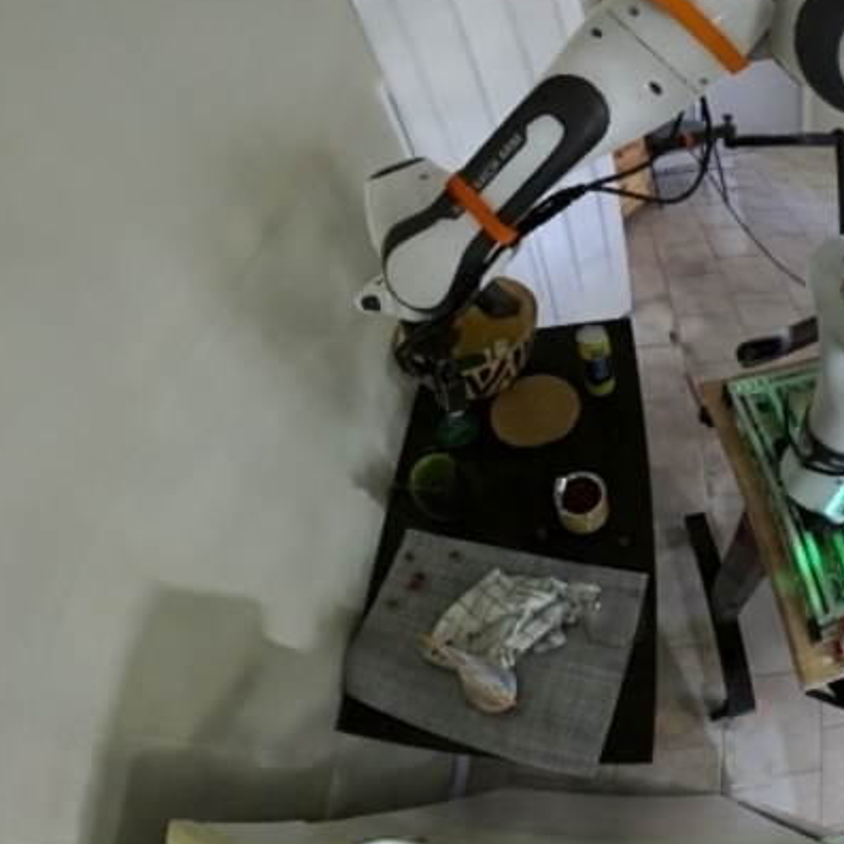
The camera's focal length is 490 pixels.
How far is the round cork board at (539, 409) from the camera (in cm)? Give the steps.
True size ≈ 17.9 cm
Endpoints: (493, 428), (575, 395)
Size in pixels = √((575 − 493)² + (428 − 395)²) = 88 px
Distance from the camera = focal length × true size ÷ size in pixels = 490 × 17.9 ÷ 88 = 99.7 cm
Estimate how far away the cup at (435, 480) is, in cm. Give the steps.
True size ≈ 12.2 cm
Endpoints: (416, 461), (465, 509)
Size in pixels = √((465 − 416)² + (509 − 461)²) = 69 px
Distance from the camera = focal length × true size ÷ size in pixels = 490 × 12.2 ÷ 69 = 86.6 cm
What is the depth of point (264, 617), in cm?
59.8
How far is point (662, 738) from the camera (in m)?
1.088
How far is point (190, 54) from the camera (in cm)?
46.1
